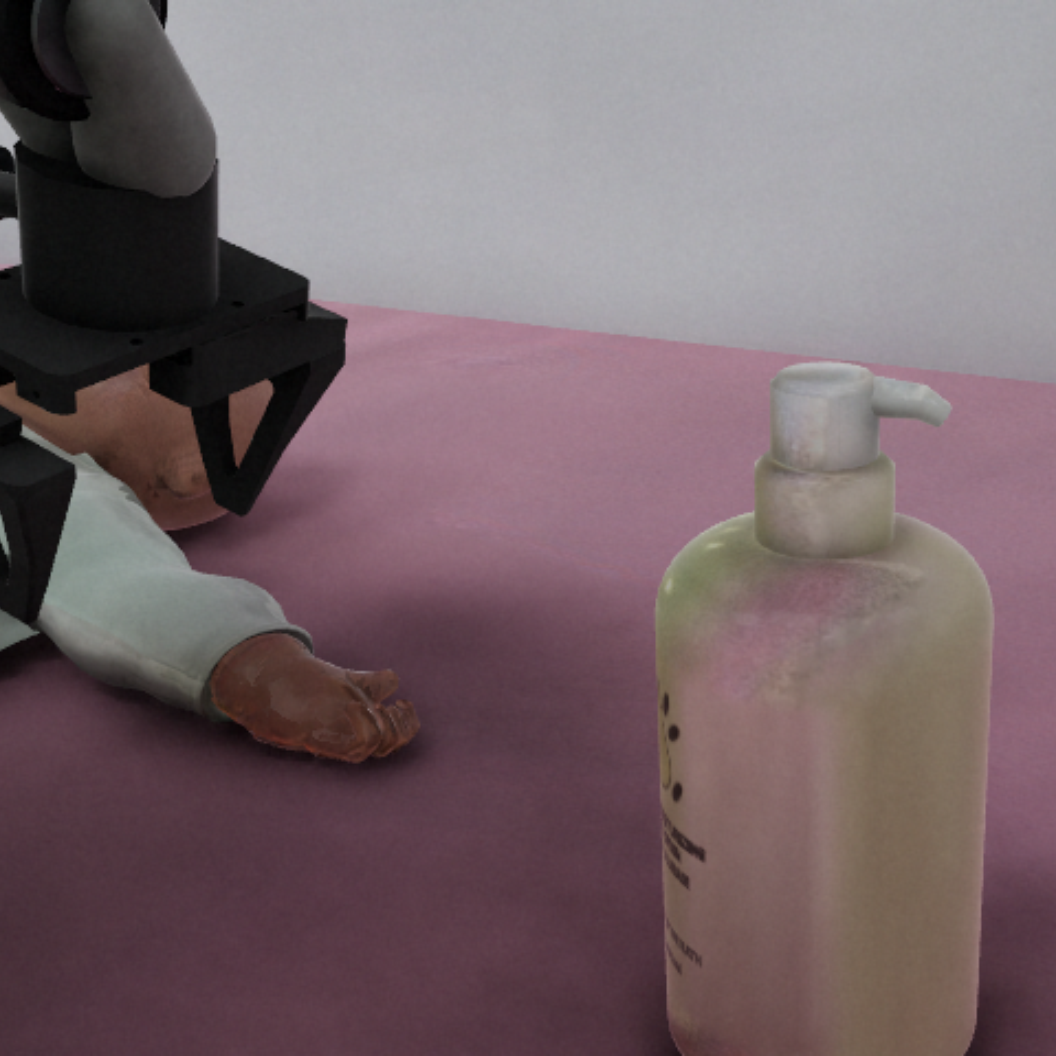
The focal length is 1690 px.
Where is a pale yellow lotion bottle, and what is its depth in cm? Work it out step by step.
Location: (826, 757)
Opposite edges: (657, 709), (990, 709)
Apparent span = 990 − 657 = 333 px
Real span ≈ 7.7 cm
Distance = focal length × real span ÷ apparent span = 1690 × 7.7 ÷ 333 = 39.1 cm
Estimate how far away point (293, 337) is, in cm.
55.8
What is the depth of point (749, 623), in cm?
36.8
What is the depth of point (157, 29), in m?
0.444
